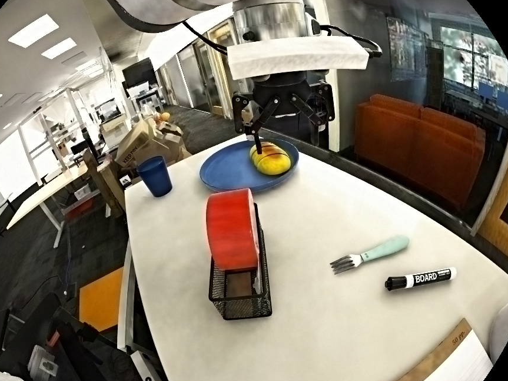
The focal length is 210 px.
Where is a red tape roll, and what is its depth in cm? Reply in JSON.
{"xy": [240, 239], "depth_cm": 21.7}
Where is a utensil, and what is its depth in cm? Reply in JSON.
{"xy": [399, 243], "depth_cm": 23.7}
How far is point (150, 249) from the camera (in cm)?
36.2
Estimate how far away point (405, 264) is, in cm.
21.9
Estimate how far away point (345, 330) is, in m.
0.19
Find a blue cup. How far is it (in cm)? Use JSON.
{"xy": [159, 174], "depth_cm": 46.5}
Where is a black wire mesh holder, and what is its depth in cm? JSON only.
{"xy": [262, 257], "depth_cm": 22.7}
